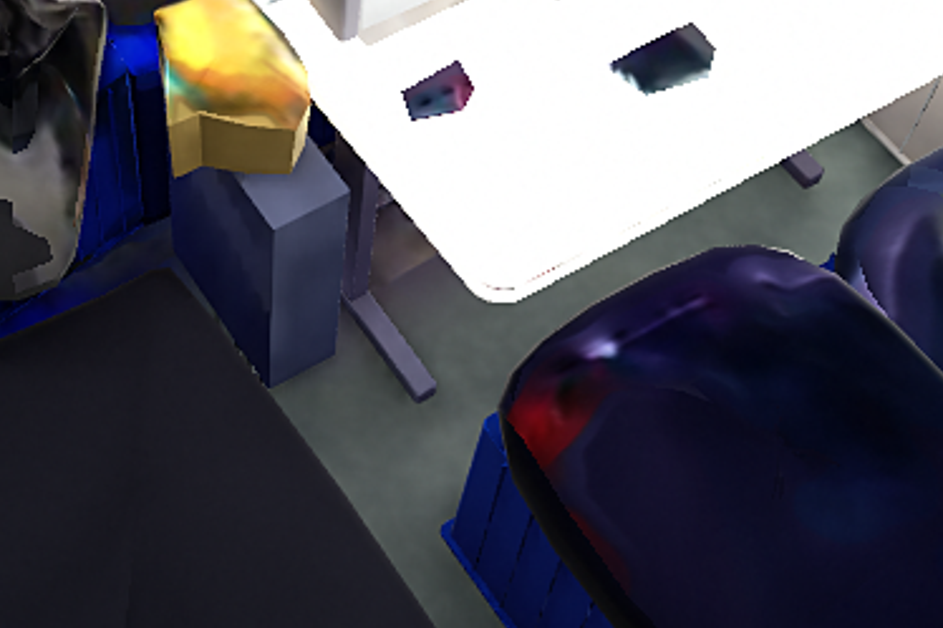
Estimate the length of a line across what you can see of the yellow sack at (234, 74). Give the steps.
Real size ≈ 25.8 cm
Edges: (161, 84), (304, 66)
Size in the image = √((304 - 161)² + (84 - 66)²) = 144 px
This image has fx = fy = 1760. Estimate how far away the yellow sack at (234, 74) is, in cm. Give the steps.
Depth = focal length · real size / size in the image = 1760 · 25.8 / 144 = 315.3 cm
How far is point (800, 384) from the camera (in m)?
2.78
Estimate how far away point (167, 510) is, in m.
2.83
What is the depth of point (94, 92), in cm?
328.2
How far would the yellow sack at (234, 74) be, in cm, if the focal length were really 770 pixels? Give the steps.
Depth = focal length · real size / size in the image = 770 · 25.8 / 144 = 138.0 cm
